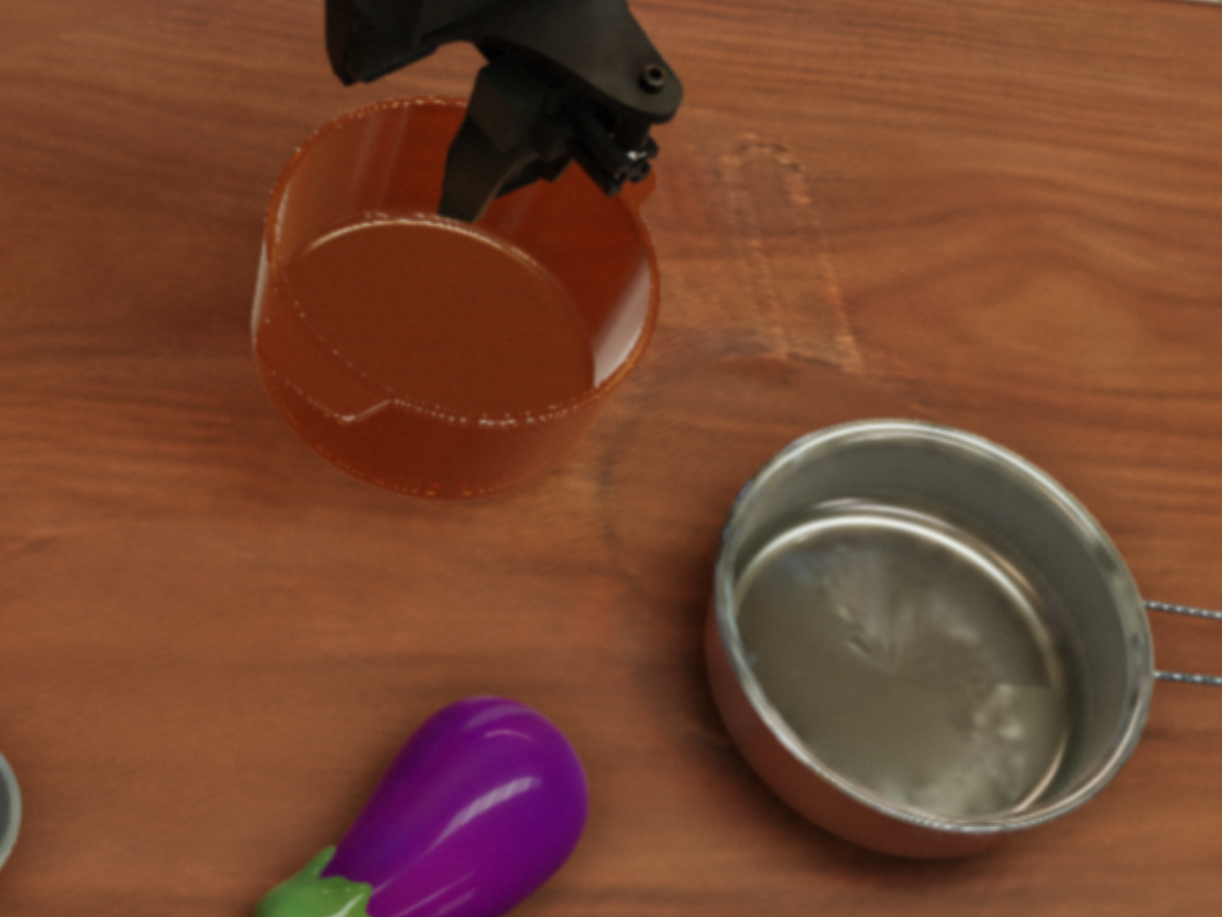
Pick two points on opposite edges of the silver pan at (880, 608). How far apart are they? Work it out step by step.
Real size ≈ 8.2 cm
Opposite edges: (952, 857), (1107, 533)
Apparent size = √((1107 − 952)² + (857 − 533)²) = 359 px
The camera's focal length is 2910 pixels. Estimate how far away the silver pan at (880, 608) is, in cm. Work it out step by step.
Depth = focal length × real size / apparent size = 2910 × 8.2 / 359 = 66.5 cm
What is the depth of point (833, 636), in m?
0.637
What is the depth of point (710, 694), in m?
0.620
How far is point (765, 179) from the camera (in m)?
0.708
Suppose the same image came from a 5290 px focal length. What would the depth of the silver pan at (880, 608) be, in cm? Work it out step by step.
Depth = focal length × real size / apparent size = 5290 × 8.2 / 359 = 120.8 cm
